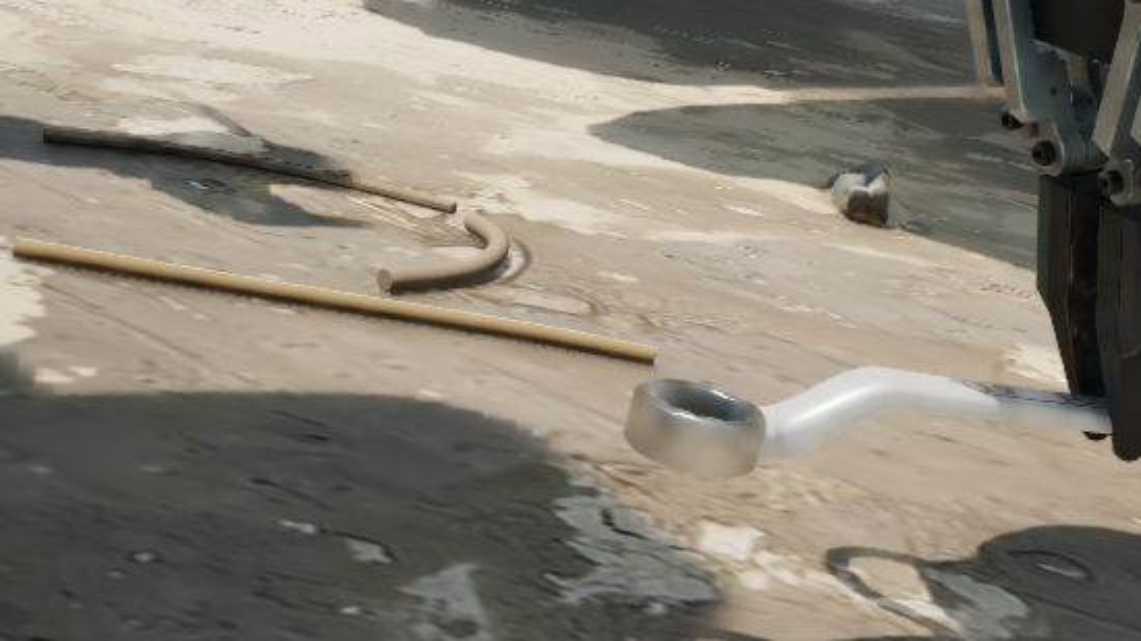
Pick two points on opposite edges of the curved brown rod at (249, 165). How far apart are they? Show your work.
True span: about 15.2 cm
Opposite edges: (43, 130), (456, 202)
Span in the image = sqrt((456 - 43)^2 + (202 - 130)^2) = 419 px
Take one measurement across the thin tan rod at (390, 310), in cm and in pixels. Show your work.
True span: about 19.0 cm
Opposite edges: (14, 246), (655, 355)
Span in the image = sqrt((655 - 14)^2 + (355 - 246)^2) = 650 px
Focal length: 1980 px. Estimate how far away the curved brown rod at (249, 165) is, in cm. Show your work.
Depth = focal length * true span / span in the image = 1980 * 15.2 / 419 = 71.8 cm
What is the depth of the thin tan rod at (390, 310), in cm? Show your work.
Depth = focal length * true span / span in the image = 1980 * 19.0 / 650 = 57.9 cm
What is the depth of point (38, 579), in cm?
37.9
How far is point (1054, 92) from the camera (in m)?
0.411
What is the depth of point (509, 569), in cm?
43.0
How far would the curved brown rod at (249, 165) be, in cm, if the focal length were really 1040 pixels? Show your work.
Depth = focal length * true span / span in the image = 1040 * 15.2 / 419 = 37.7 cm
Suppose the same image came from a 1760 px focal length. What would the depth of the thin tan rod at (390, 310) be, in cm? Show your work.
Depth = focal length * true span / span in the image = 1760 * 19.0 / 650 = 51.4 cm
